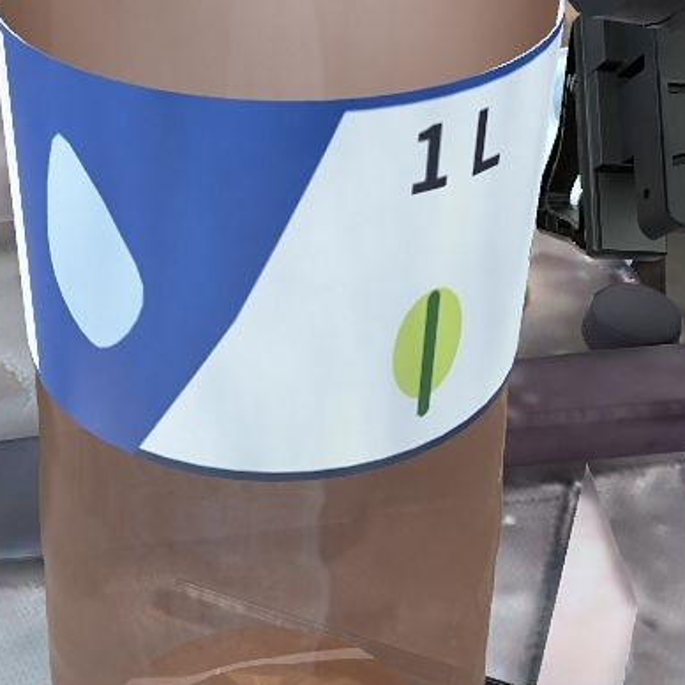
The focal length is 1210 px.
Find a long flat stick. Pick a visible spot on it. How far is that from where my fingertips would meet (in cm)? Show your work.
Where the fingertips would meet: at (138, 480), depth: about 9.5 cm
Long flat stick: at (583, 602), depth: about 30.4 cm
Forward = object depth - fingertip depth = 30.4 - 9.5 = 20.9 cm
Right of the fingertips: about 8.7 cm
Down from the fingertips: about 4.6 cm
Straight-line distance = sqrt(forward^2 + right^2 + down^2) = sqrt(20.9^2 + 8.7^2 + 4.6^2) = 23.1 cm
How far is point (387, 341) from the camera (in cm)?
13.9
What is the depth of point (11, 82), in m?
0.135
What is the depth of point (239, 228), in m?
0.127
